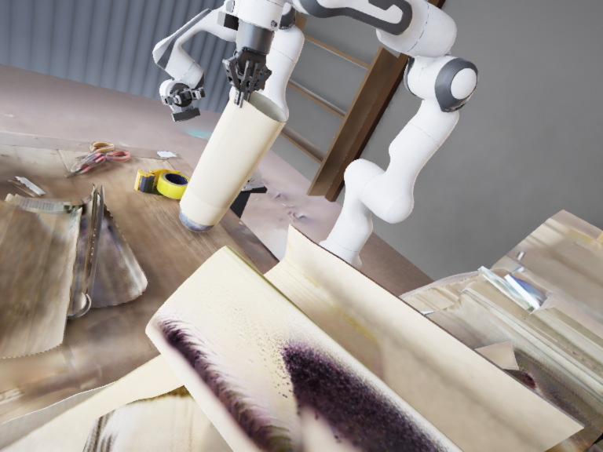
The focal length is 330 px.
From the viewpoint of this photo, the long beige tube at (217, 163) is 861mm away.
Of the yellow tape dispenser at (162, 187) and the spot at (239, 166), the one in front from the camera's view is the spot at (239, 166).
Between the spot at (176, 449) and the spot at (118, 207), the one more in the foreground is the spot at (176, 449).
A string stretched from the yellow tape dispenser at (162, 187) to the long beige tube at (217, 163) would measure 330mm.
